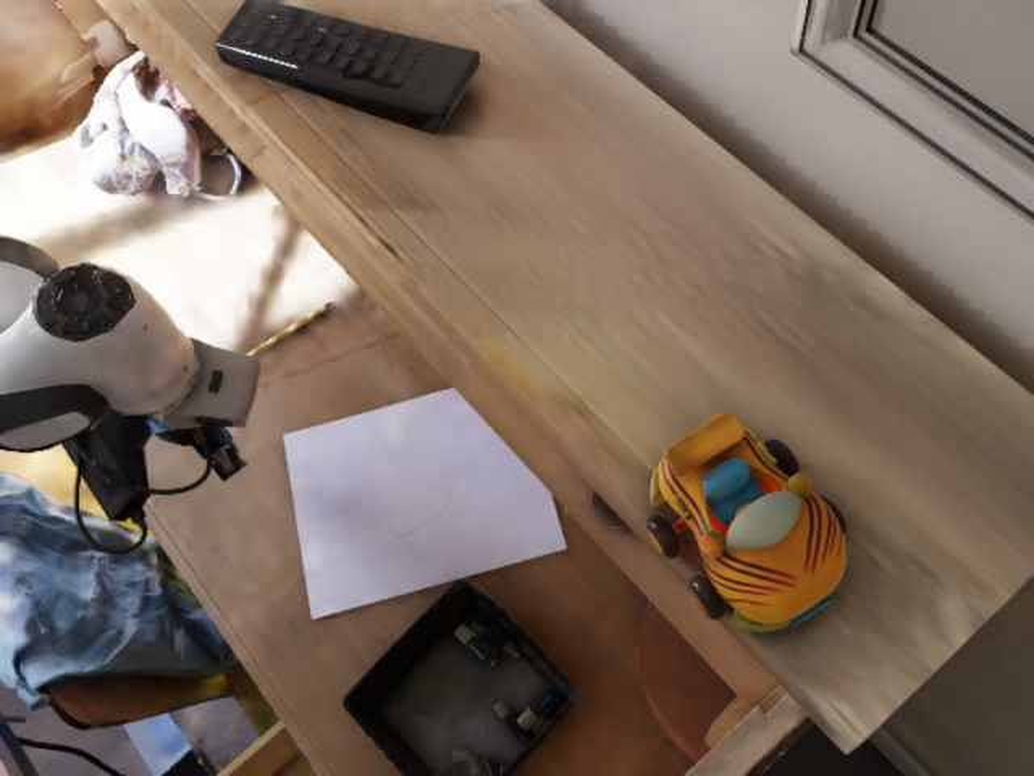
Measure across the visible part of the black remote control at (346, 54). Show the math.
Actual size ≈ 6.5 cm
Edge pixels: (335, 101), (354, 22)
Size in pixels = sqrt((354 - 335)^2 + (101 - 22)^2) = 81 px
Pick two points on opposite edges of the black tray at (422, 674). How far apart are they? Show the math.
Actual size ≈ 17.4 cm
Edge pixels: (395, 767), (528, 634)
Size in pixels = sqrt((528 - 395)^2 + (767 - 634)^2) = 188 px
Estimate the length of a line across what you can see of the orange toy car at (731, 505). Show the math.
Actual size ≈ 12.1 cm
Edge pixels: (683, 438), (809, 615)
Size in pixels = sqrt((809 - 683)^2 + (615 - 438)^2) = 217 px
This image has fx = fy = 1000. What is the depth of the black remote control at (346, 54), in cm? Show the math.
Depth = focal length * actual size / size in pixels = 1000 * 6.5 / 81 = 80.2 cm
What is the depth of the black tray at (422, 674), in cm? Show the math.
Depth = focal length * actual size / size in pixels = 1000 * 17.4 / 188 = 92.6 cm
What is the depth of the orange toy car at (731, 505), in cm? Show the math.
Depth = focal length * actual size / size in pixels = 1000 * 12.1 / 217 = 55.8 cm
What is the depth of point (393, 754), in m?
0.941
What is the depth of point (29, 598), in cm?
111.5
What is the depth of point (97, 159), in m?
1.256
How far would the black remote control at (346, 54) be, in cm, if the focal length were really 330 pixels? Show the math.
Depth = focal length * actual size / size in pixels = 330 * 6.5 / 81 = 26.5 cm
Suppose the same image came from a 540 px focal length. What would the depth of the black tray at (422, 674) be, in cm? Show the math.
Depth = focal length * actual size / size in pixels = 540 * 17.4 / 188 = 50.0 cm
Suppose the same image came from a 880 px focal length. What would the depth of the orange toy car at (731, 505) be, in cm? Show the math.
Depth = focal length * actual size / size in pixels = 880 * 12.1 / 217 = 49.1 cm
